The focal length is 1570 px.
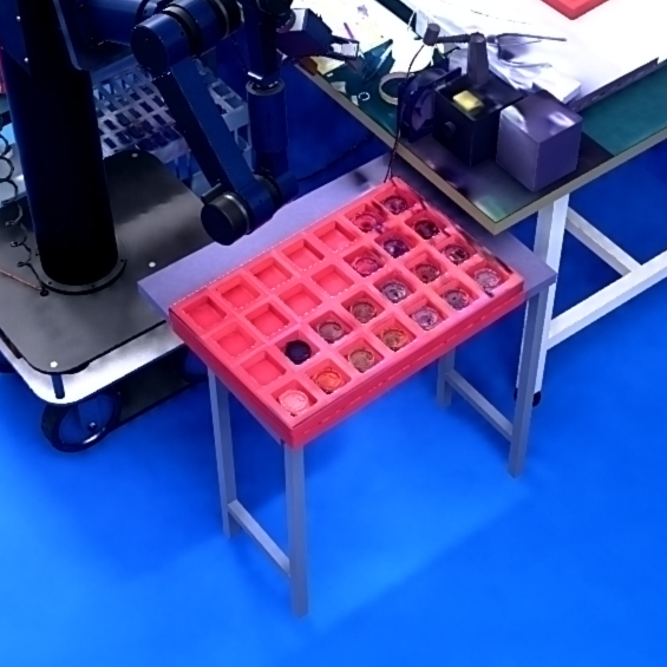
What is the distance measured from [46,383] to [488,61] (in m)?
1.09

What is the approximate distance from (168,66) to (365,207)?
2.157ft

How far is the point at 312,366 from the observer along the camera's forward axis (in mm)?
2680

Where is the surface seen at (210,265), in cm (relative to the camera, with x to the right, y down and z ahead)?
(-22.8, -12.7, 292.1)

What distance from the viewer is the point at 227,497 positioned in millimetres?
3155

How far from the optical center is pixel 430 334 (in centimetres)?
272.7

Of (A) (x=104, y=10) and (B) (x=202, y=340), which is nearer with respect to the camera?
(A) (x=104, y=10)

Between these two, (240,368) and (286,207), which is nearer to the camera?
(240,368)

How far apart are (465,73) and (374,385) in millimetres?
643

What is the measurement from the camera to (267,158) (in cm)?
248.6

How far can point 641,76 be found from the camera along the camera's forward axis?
3.08 metres

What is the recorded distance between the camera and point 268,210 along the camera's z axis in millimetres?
2479

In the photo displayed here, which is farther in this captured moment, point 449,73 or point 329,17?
point 329,17

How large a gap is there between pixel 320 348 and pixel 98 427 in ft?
2.81

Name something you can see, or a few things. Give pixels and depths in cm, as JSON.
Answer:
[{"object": "black box", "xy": [450, 126], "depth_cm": 288.7}, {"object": "red tray", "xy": [314, 288], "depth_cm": 280.1}]

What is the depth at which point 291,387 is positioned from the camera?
2670 millimetres

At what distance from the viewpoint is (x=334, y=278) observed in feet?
9.33

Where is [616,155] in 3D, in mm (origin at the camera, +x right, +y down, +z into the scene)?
(531, -334, 2945)
